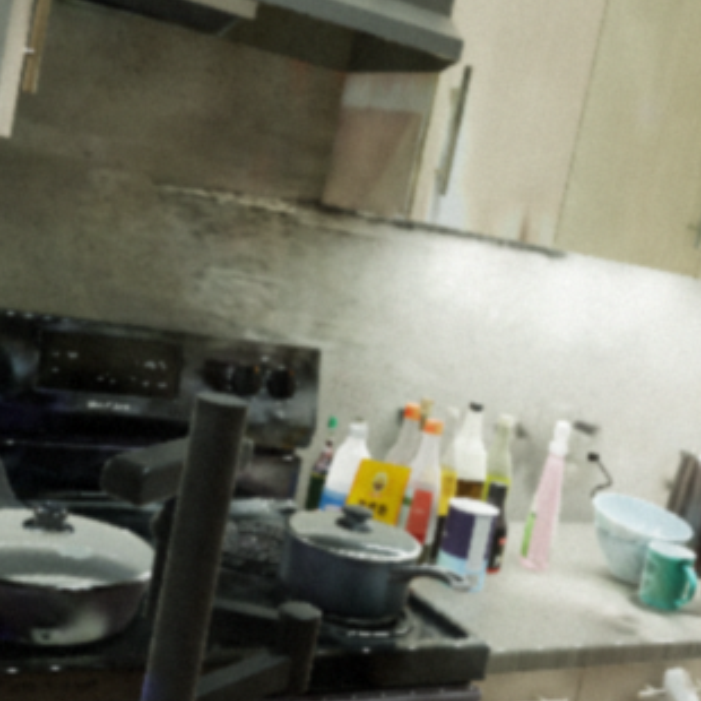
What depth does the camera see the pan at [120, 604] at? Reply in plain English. 1.2 m from the camera.
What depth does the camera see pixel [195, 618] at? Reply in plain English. 0.7 m from the camera.
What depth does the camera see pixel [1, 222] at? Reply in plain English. 1.7 m from the camera.
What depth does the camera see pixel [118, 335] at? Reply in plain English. 1.7 m from the camera.
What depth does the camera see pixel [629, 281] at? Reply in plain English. 2.4 m from the camera.
